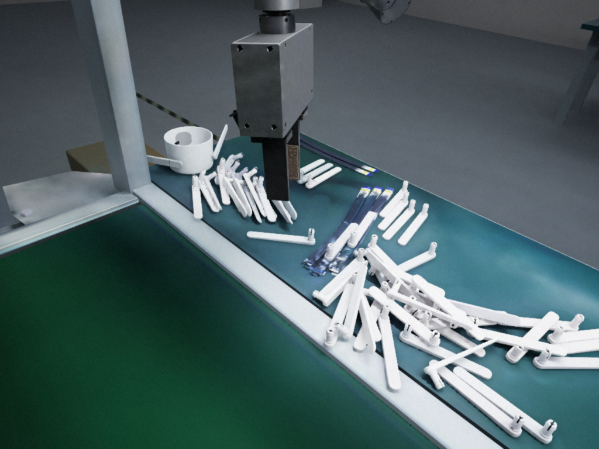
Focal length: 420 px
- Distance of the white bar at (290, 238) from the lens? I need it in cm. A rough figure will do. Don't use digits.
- Sixty-three centimetres.
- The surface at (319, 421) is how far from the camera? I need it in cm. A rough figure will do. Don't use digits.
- Forty-two centimetres.
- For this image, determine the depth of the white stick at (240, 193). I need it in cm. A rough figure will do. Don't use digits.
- Seventy centimetres.
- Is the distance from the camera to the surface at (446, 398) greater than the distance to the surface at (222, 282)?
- No.
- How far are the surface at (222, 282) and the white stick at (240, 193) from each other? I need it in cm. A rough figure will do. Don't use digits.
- Nineteen centimetres.
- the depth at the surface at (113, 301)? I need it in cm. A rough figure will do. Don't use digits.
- Fifty-three centimetres.
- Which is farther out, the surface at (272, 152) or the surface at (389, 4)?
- The surface at (389, 4).
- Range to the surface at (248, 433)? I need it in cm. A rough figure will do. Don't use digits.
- Forty centimetres.
